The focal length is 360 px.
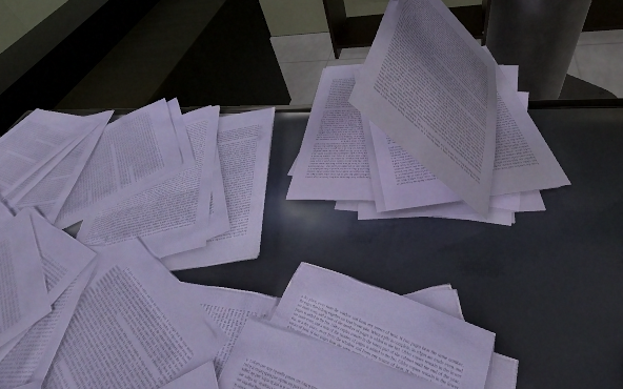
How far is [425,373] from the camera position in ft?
1.06

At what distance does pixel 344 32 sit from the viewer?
2032 millimetres

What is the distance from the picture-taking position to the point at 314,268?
41.0 centimetres

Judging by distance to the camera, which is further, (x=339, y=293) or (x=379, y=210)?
(x=379, y=210)

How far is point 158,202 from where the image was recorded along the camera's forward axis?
21.49 inches

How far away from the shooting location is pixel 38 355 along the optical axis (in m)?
0.44

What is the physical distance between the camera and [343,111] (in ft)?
1.86

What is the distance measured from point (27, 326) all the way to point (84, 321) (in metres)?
0.08

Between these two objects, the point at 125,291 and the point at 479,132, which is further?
the point at 125,291

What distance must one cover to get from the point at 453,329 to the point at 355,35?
76.21 inches

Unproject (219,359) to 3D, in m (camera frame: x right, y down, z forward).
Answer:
(-0.094, 0.170, 0.384)

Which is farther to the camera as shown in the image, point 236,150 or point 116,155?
point 116,155

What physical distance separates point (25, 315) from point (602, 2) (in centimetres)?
234.4

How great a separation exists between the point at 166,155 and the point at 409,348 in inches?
18.95

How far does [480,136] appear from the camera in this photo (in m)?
0.43

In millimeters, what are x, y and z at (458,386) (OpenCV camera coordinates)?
(129, 167, 311)

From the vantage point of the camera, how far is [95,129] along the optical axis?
2.333ft
